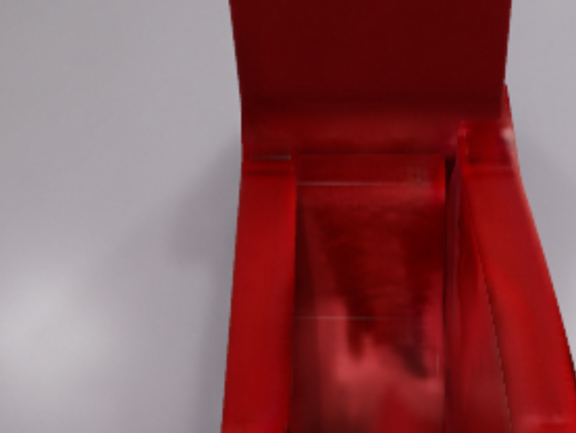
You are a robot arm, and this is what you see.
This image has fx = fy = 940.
the surface at (x=473, y=3) camera range ... 17.5 centimeters.
distance from camera to the surface at (x=269, y=113) ... 20.2 centimeters.
range to the surface at (x=412, y=98) ... 19.7 centimeters.
camera-to-surface at (x=17, y=146) distance ... 27.2 centimeters.
